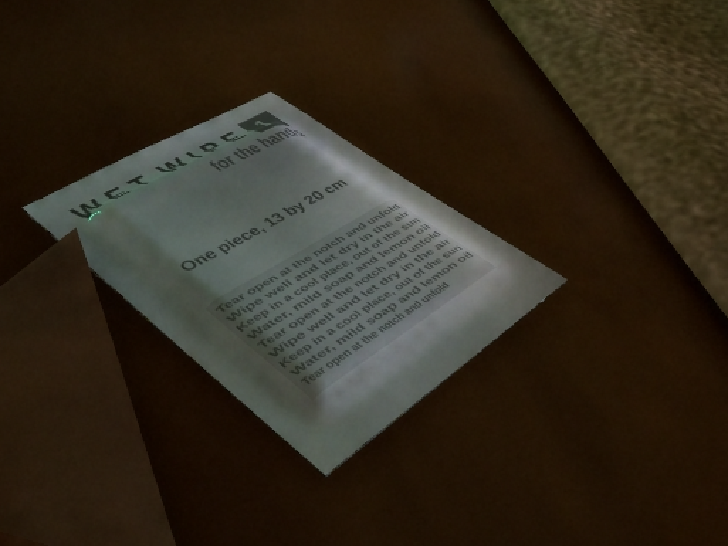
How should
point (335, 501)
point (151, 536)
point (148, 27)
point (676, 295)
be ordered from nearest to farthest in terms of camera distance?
point (151, 536) → point (335, 501) → point (676, 295) → point (148, 27)

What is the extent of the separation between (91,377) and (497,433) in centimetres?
6.7

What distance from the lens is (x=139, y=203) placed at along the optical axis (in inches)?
7.43

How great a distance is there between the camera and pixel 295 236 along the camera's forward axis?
0.19 m

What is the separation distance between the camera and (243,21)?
245 millimetres

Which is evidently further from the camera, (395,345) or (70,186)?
(70,186)

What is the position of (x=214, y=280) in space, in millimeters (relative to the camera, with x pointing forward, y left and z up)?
(177, 26, -1)

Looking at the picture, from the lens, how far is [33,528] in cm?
12.2

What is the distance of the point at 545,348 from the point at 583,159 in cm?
5.9

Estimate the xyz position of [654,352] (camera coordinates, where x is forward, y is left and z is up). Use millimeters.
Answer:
(183, -54, -15)

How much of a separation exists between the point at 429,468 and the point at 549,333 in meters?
0.04

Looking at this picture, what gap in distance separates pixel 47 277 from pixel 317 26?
120 mm

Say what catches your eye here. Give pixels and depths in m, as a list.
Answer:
- small white printed packet (329, 345): 0.170 m

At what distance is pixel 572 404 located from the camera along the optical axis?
172 mm

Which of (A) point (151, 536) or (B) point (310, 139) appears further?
(B) point (310, 139)

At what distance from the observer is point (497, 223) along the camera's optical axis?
0.20m

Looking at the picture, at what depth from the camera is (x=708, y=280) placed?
0.633 ft

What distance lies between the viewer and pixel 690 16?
25.2 centimetres
